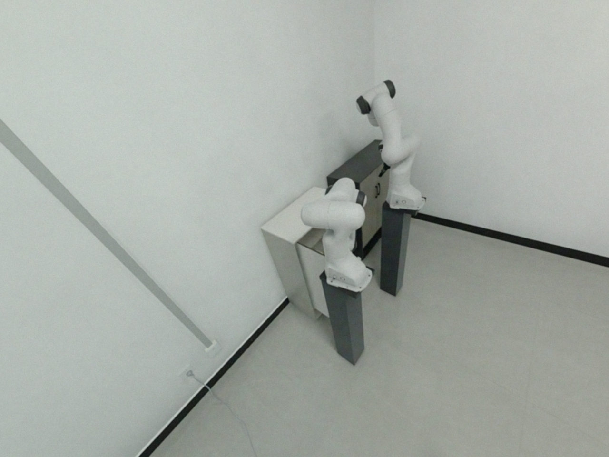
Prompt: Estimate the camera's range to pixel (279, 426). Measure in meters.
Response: 1.40 m, roughly.

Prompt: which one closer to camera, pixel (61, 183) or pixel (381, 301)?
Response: The nearer one is pixel (61, 183).

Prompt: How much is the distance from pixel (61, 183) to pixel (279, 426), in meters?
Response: 1.66 m or so.

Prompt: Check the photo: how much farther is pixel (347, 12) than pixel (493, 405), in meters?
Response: That's about 0.30 m.

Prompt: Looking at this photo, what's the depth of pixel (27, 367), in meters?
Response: Approximately 0.88 m.

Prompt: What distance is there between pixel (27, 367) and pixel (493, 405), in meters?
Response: ~2.24 m

